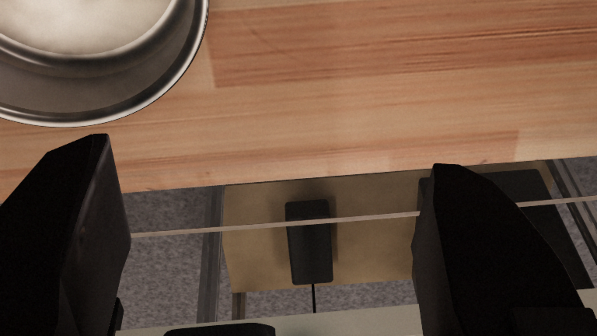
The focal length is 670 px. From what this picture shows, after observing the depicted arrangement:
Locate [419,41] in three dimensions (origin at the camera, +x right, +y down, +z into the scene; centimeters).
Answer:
(4.3, -4.5, 23.7)

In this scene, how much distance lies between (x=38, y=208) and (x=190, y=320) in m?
1.160

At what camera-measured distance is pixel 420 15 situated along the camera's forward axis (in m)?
0.230

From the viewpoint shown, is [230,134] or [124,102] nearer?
[124,102]

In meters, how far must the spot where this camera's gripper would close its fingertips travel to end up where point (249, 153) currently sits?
0.145

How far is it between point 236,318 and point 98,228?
3.029ft

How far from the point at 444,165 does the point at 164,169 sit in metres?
0.174

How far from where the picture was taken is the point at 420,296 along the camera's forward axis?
11.5 centimetres

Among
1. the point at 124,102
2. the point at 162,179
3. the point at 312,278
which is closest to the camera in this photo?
the point at 124,102

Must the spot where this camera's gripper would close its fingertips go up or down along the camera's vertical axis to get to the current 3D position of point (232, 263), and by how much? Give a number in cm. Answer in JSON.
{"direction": "down", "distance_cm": 13.5}

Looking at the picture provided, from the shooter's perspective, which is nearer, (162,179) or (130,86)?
(130,86)

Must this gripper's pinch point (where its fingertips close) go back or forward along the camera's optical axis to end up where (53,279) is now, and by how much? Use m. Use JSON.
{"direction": "back", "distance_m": 0.034}

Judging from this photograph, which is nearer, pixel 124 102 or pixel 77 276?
pixel 77 276

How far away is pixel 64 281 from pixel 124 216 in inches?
1.28

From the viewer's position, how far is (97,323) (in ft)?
0.351

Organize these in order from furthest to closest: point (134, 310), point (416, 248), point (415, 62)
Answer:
point (134, 310), point (415, 62), point (416, 248)

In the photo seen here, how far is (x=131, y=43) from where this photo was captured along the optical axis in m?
0.230

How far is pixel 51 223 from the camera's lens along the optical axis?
9.6 cm

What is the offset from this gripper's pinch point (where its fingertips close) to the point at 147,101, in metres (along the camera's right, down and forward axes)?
(-0.044, -0.026, 0.090)

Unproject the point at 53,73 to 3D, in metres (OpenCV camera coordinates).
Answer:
(-0.085, -0.033, 0.231)

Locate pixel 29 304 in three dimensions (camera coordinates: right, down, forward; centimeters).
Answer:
(-3.5, 1.8, 8.6)

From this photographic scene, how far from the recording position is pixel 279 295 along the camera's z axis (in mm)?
1181

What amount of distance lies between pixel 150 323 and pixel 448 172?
3.850 feet

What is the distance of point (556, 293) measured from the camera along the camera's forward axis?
0.090 meters

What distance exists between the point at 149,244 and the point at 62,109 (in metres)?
0.886

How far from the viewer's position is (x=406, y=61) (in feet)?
0.794

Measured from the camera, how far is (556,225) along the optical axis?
0.807m
